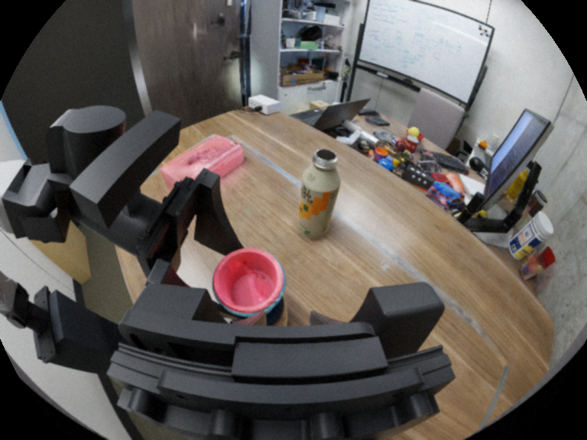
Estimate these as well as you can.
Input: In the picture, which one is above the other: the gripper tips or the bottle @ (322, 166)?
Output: In the picture, the bottle @ (322, 166) is above the gripper tips.
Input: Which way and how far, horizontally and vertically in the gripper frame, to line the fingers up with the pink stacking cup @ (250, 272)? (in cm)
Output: It's 4.5 cm left and 3.6 cm down.
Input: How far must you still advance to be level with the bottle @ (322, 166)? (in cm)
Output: 21.3 cm forward.
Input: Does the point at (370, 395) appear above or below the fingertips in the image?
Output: The point at (370, 395) appears below the fingertips in the image.
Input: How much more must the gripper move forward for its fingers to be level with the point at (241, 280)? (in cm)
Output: 8.7 cm ahead.
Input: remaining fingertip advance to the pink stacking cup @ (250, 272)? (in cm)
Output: 9.5 cm.
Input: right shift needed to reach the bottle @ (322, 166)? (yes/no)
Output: Yes
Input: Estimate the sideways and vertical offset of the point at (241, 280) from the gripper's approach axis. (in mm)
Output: Go 55 mm left and 43 mm down.
